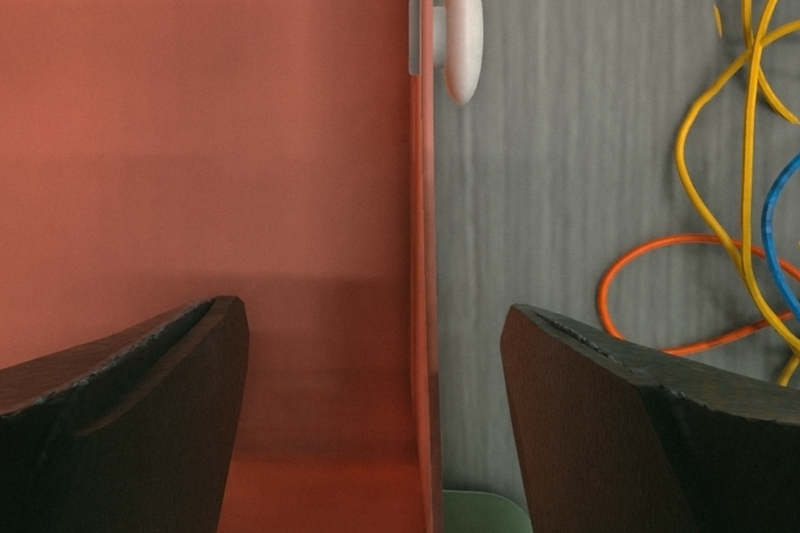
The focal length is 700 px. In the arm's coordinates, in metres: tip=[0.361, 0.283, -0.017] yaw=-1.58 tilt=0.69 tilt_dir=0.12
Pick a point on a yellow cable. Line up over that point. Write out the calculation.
Yellow cable: pixel (743, 266)
Where the gripper would land: (396, 252)
Error right in the image ≈ 0.072 m
Error up in the image ≈ 0.000 m
Image right, in the arm's axes = (cos(yaw), sin(yaw)) = (cos(-1.58), sin(-1.58)) = (-0.009, -1.000)
Image up, in the arm's axes = (-sin(yaw), cos(yaw)) = (1.000, -0.009)
Move = error right · image right + error up · image up = 0.072 · (-0.009, -1.000) + 0.000 · (1.000, -0.009) = (-0.001, -0.072) m
Goal = tip + move = (0.361, 0.283) + (-0.001, -0.072) = (0.360, 0.211) m
Distance to move = √((-0.001)² + (-0.072)²) = 0.072 m
Lined up already (within 0.02 m)? 0.072 ≥ 0.02, so no
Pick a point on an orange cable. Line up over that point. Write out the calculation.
Orange cable: pixel (602, 289)
Where the gripper would land: (396, 252)
Error right in the image ≈ 0.047 m
Error up in the image ≈ -0.008 m
Image right, in the arm's axes = (cos(yaw), sin(yaw)) = (cos(-1.58), sin(-1.58)) = (-0.009, -1.000)
Image up, in the arm's axes = (-sin(yaw), cos(yaw)) = (1.000, -0.009)
Move = error right · image right + error up · image up = 0.047 · (-0.009, -1.000) + (-0.008) · (1.000, -0.009) = (-0.008, -0.047) m
Goal = tip + move = (0.361, 0.283) + (-0.008, -0.047) = (0.353, 0.236) m
Distance to move = √((-0.008)² + (-0.047)²) = 0.048 m
Lined up already (within 0.02 m)? 0.048 ≥ 0.02, so no
